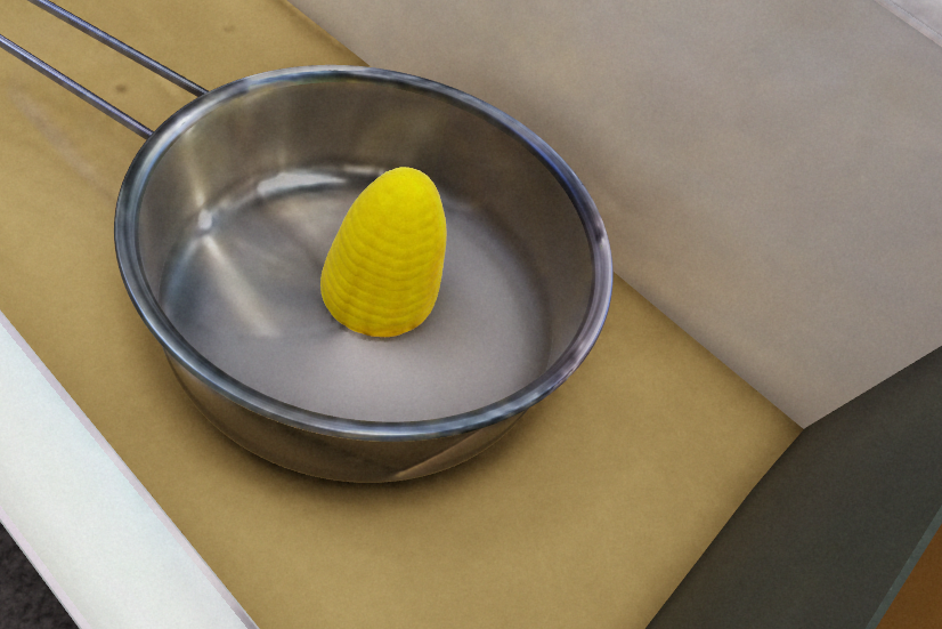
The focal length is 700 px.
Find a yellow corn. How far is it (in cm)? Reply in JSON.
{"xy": [399, 240], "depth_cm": 15.6}
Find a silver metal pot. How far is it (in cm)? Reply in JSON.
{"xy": [518, 234], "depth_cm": 19.4}
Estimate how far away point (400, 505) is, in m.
0.16
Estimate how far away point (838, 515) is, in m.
0.12
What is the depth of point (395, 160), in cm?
20.1
